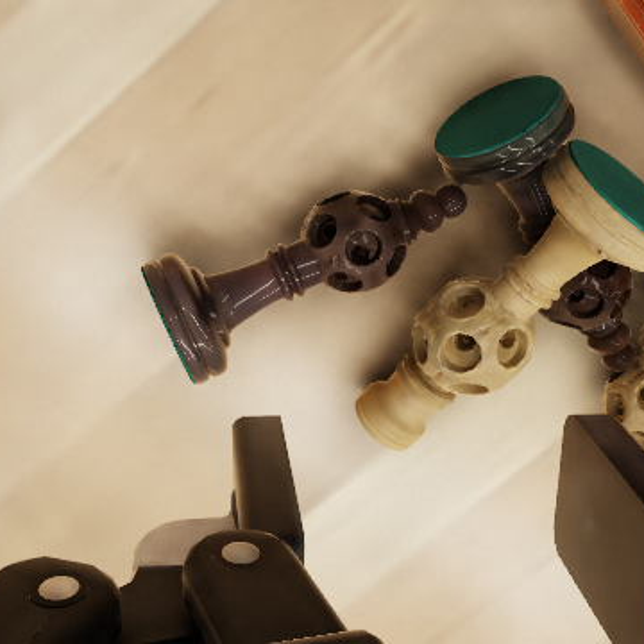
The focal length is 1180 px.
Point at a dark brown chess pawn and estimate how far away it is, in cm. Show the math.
Location: (507, 131)
Edge pixels: (489, 184), (566, 91)
Size in pixels = √((566 - 489)² + (184 - 91)²) = 121 px
Real size ≈ 2.4 cm
Distance = focal length · real size / size in pixels = 1180 · 2.4 / 121 = 23.4 cm
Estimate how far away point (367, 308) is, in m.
0.267
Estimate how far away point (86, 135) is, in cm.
25.1
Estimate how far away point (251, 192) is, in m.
0.256
